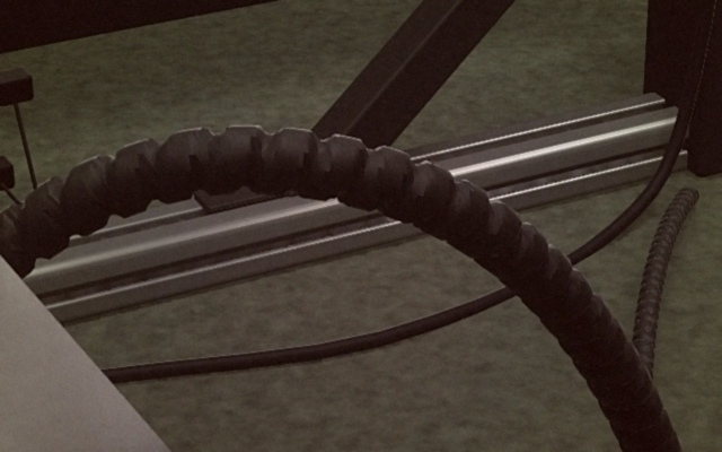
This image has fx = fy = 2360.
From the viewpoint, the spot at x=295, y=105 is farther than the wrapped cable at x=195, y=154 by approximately 1.26 m.
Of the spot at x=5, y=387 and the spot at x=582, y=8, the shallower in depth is the spot at x=5, y=387.
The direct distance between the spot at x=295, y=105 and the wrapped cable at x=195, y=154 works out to 1.27 m.
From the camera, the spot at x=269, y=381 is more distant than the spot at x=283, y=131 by 0.93 m.
